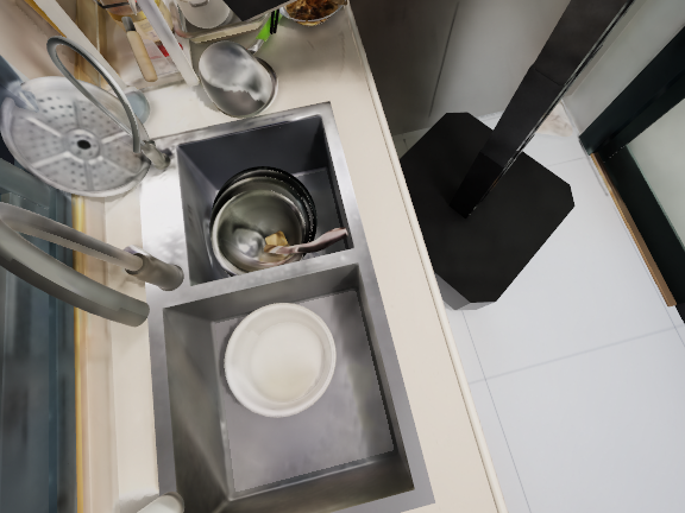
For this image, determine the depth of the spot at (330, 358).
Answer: 0.714 m
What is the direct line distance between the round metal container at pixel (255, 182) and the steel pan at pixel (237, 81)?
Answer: 0.196 m
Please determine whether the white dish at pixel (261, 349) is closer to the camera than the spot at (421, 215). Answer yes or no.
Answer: Yes
